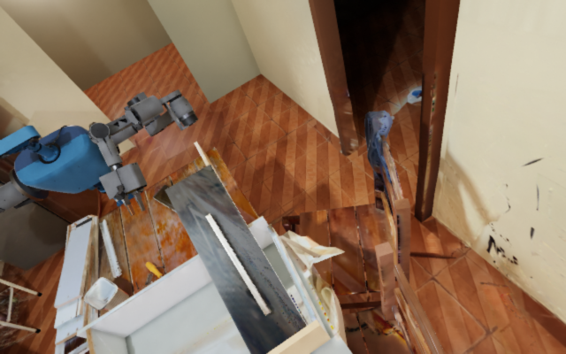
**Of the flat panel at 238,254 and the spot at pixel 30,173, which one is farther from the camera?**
spot at pixel 30,173

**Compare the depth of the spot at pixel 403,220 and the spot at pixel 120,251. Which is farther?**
spot at pixel 120,251

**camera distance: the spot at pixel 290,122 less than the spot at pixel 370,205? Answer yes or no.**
No

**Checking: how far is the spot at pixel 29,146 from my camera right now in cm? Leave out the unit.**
107.2

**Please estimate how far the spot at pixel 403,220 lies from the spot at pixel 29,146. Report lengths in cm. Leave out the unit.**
130.1

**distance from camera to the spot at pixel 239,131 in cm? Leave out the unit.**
283.9

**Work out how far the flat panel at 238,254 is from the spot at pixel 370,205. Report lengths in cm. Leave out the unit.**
73.5

